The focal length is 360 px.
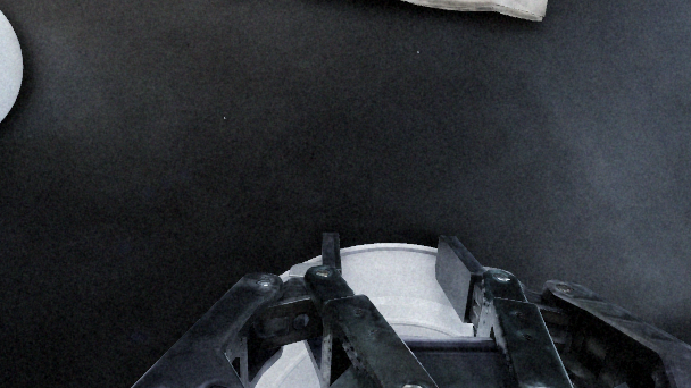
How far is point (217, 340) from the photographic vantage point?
0.085 meters

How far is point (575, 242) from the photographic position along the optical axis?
18.1 centimetres

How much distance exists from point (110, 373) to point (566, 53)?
267mm

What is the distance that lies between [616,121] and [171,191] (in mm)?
220

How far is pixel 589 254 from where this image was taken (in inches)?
7.16

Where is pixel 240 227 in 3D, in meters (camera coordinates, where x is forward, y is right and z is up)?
(0.169, -0.050, -0.016)

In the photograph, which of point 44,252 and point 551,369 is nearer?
point 551,369

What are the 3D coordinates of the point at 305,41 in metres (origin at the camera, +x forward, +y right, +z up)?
(0.171, -0.019, 0.073)

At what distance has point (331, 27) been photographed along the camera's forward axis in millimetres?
172

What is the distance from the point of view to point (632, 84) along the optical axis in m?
0.184

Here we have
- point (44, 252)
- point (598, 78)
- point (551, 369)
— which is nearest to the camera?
point (551, 369)

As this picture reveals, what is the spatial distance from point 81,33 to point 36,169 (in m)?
0.066

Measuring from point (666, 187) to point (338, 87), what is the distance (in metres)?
0.173

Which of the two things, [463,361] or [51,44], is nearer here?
[463,361]

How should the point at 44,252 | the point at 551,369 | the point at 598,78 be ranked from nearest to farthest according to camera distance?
the point at 551,369
the point at 44,252
the point at 598,78

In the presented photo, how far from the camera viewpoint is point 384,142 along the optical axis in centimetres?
17.4

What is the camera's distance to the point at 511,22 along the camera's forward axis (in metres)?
0.179

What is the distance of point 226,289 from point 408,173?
10.3 cm

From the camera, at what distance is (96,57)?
0.538 feet

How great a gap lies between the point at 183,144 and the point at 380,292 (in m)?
0.114

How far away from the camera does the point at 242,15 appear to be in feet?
0.555

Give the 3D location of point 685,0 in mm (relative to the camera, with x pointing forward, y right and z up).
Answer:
(187, 172, 98)

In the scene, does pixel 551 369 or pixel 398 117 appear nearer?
pixel 551 369
